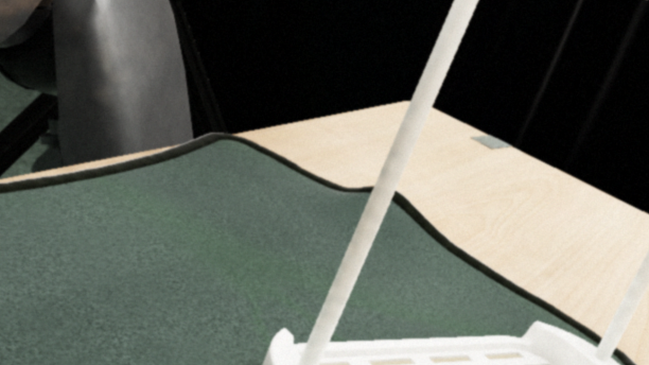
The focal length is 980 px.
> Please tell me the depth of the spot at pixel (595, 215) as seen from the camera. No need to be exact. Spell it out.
seventy centimetres
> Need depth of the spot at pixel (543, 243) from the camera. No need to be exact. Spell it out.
sixty-one centimetres
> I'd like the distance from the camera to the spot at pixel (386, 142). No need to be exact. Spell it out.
sixty-nine centimetres
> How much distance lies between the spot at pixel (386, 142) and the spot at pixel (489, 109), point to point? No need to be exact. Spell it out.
one hundred twenty-nine centimetres
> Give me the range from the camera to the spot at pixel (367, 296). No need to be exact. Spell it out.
forty-four centimetres
